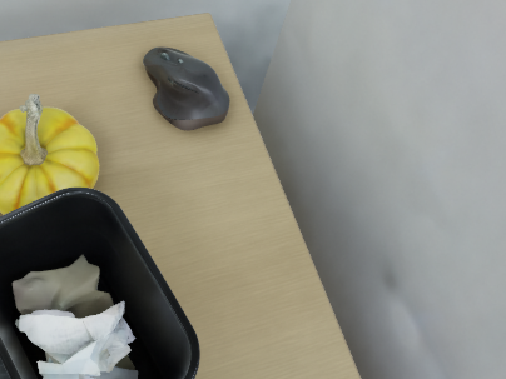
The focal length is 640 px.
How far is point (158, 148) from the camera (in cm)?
74.4
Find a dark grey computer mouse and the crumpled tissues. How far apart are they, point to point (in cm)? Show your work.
Dark grey computer mouse: pixel (184, 74), depth ≈ 74.0 cm
Crumpled tissues: pixel (61, 373), depth ≈ 49.4 cm
Gap in the image plane ≈ 29.0 cm
Depth gap = 74.0 - 49.4 = 24.6 cm
Total distance = sqrt(gap in the image plane^2 + depth gap^2) = sqrt(29.0^2 + 24.6^2) = 38.0 cm
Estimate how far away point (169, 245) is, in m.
0.69
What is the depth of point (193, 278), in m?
0.68
